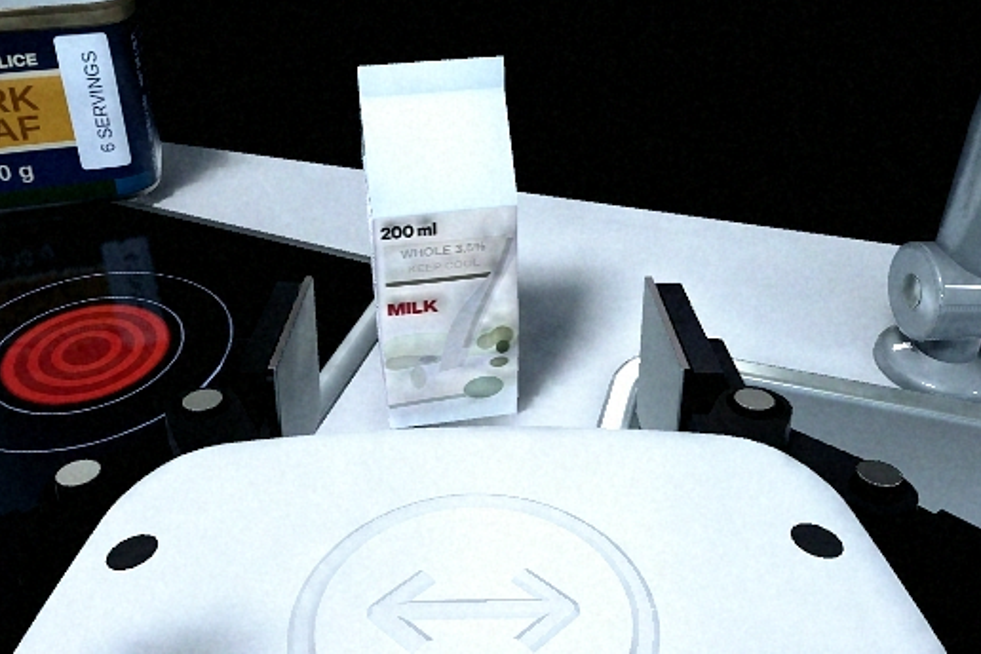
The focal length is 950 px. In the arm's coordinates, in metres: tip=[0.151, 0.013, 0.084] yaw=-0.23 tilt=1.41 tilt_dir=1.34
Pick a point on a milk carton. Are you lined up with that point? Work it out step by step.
Milk carton: pixel (464, 326)
Going straight down, the gripper lands at: (480, 535)
Offset right in the picture ≈ -0.004 m
Offset up in the picture ≈ 0.041 m
Picture right, in the arm's axes = (cos(yaw), sin(yaw)) = (cos(-0.23), sin(-0.23)) = (0.974, -0.228)
Picture up, in the arm's axes = (-sin(yaw), cos(yaw)) = (0.228, 0.974)
Move = offset right × picture right + offset up × picture up = -0.004 × (0.974, -0.228) + 0.041 × (0.228, 0.974) = (0.005, 0.041) m
Target = tip + move = (0.151, 0.013) + (0.005, 0.041) = (0.156, 0.054) m
Length of the move = √(0.005² + 0.041²) = 0.041 m
Lined up (within 0.02 m)? 0.041 ≥ 0.02, so no
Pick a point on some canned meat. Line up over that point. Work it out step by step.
Canned meat: pixel (73, 113)
Going straight down, the gripper lands at: (480, 535)
Offset right in the picture ≈ -0.156 m
Offset up in the picture ≈ 0.165 m
Picture right, in the arm's axes = (cos(yaw), sin(yaw)) = (cos(-0.23), sin(-0.23)) = (0.974, -0.228)
Picture up, in the arm's axes = (-sin(yaw), cos(yaw)) = (0.228, 0.974)
Move = offset right × picture right + offset up × picture up = -0.156 × (0.974, -0.228) + 0.165 × (0.228, 0.974) = (-0.114, 0.196) m
Target = tip + move = (0.151, 0.013) + (-0.114, 0.196) = (0.037, 0.209) m
Length of the move = √((-0.114)² + 0.196²) = 0.227 m
Lined up before the move (within 0.02 m)? 0.227 ≥ 0.02, so no
